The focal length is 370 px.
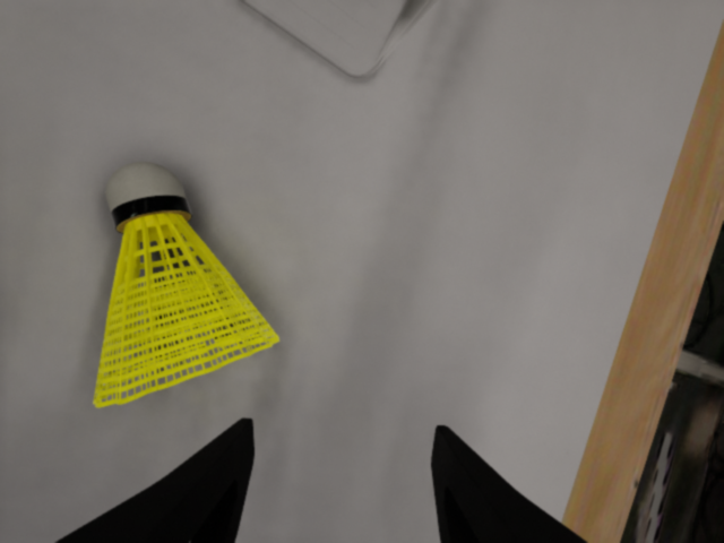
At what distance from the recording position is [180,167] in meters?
0.15

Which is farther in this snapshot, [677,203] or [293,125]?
[677,203]

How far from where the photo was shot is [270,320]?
0.17m

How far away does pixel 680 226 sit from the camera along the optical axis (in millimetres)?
268

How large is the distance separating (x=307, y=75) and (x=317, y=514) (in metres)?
0.21

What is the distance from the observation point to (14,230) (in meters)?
0.14

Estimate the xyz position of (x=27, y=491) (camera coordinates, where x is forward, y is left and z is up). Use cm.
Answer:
(14.6, 13.3, -8.7)

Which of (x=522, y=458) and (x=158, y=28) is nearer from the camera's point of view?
(x=158, y=28)

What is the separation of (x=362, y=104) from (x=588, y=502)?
1.045 feet

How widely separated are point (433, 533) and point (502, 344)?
11.5 cm

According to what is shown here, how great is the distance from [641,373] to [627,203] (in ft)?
0.45

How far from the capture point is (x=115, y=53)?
138 millimetres

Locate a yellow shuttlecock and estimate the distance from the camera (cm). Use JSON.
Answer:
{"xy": [145, 187], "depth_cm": 12.4}

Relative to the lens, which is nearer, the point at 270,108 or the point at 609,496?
the point at 270,108

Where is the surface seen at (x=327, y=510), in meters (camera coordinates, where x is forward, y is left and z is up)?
(0.188, 0.018, -0.122)

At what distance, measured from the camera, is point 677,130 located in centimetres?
22.9

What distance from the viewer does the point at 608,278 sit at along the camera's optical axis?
227 mm

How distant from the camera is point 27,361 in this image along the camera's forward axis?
0.14 meters
